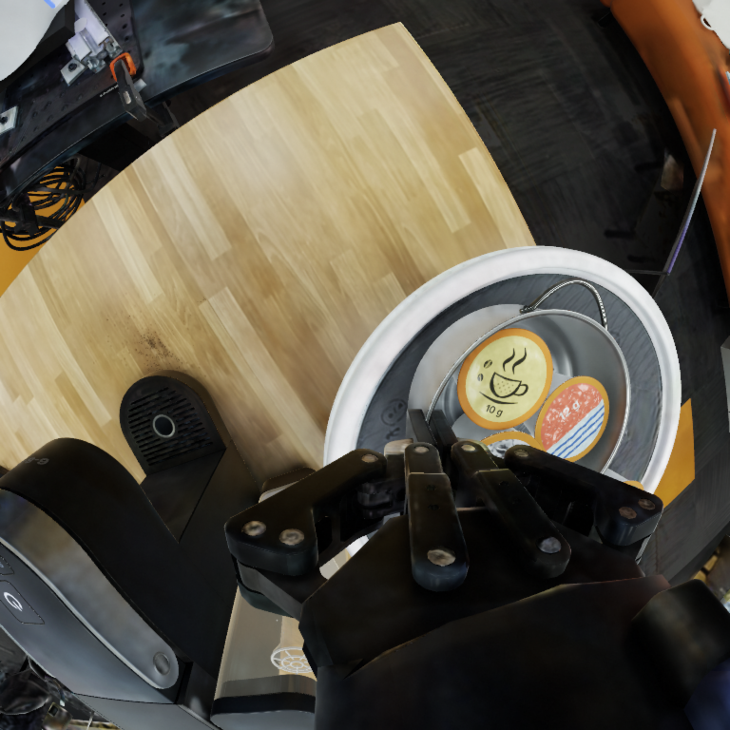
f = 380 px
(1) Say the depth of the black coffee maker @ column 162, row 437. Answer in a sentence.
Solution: It's about 388mm away.
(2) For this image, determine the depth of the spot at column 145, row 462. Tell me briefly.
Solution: 393mm, roughly.
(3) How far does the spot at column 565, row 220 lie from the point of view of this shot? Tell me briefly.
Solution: 1131mm.
